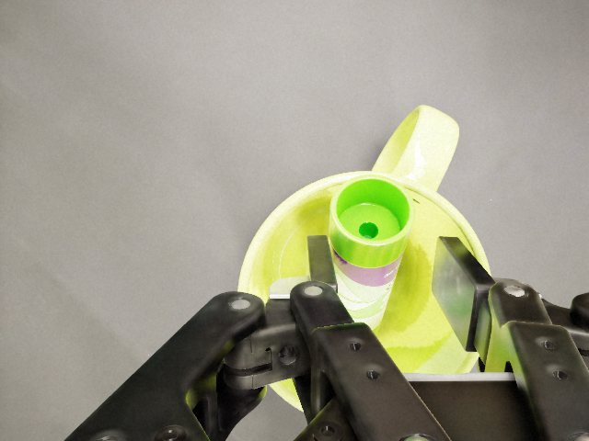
Operator: Tell me the distance from the viewpoint to the spot at (585, 163). Reply in plain English.
Robot: Roughly 0.260 m.
Operator: What's the distance to the spot at (480, 13) from the camera position? Reply in plain English.
Robot: The camera is 0.259 m from the spot at (480, 13).
Operator: Looking at this photo, is the spot at (396, 322) or the spot at (217, 323) farther from where the picture was taken? Reply in plain English.
Robot: The spot at (396, 322) sits farther back.
Operator: How far is the spot at (474, 135) away from the spot at (217, 323)? Reply in plain English.
Robot: They're about 0.199 m apart.
